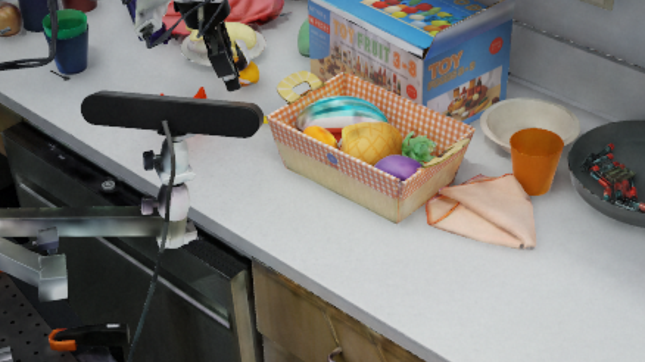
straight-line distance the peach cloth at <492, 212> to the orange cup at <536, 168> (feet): 0.3
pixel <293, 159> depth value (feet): 5.9
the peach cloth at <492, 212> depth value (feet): 5.6
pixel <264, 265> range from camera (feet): 5.6
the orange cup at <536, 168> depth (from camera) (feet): 5.7
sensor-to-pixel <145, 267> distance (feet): 6.3
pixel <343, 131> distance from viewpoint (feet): 5.8
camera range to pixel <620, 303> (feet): 5.2
